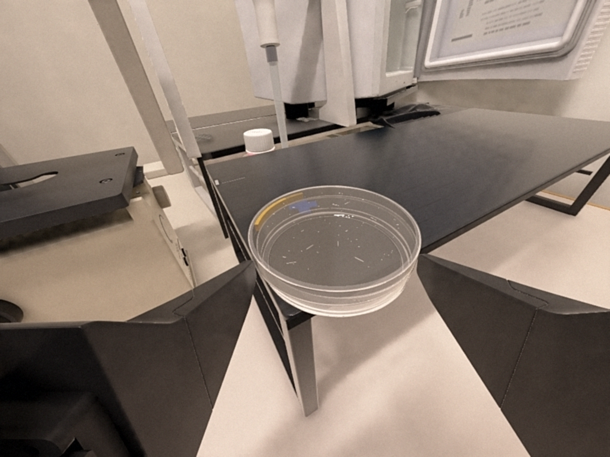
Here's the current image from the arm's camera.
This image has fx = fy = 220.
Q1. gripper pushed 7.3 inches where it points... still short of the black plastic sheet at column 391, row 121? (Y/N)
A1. Y.

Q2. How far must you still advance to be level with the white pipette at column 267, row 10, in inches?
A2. Along where the gripper points, the separation between its tips and the white pipette at column 267, row 10 is 9.3 inches.

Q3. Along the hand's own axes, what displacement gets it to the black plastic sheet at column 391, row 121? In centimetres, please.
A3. The hand-frame displacement from the fingertips to the black plastic sheet at column 391, row 121 is 13.0 centimetres to the right, 10.4 centimetres up and 33.4 centimetres forward.

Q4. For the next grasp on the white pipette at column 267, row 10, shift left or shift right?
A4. The white pipette at column 267, row 10 lies to the gripper's left.

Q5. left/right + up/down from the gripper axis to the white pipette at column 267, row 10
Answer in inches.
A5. The sideways and vertical offset from the gripper's axis to the white pipette at column 267, row 10 is 2.6 inches to the left and 8.4 inches up.

